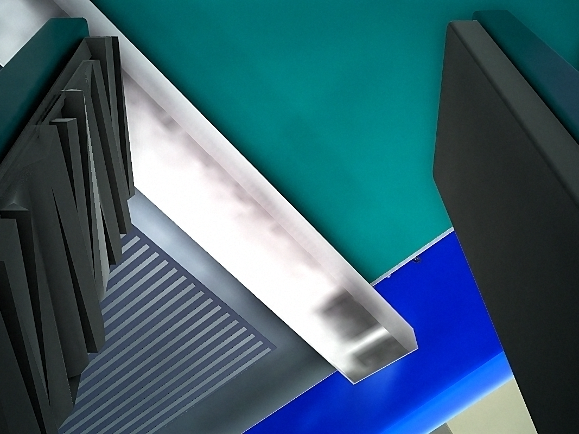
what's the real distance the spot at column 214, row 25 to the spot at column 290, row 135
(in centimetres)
2.0
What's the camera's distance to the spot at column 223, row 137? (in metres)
0.112
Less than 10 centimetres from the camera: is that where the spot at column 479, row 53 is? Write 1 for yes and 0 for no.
1
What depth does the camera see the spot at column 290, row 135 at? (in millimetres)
115
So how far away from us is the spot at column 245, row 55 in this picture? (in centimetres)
10.8
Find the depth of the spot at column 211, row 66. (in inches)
4.3
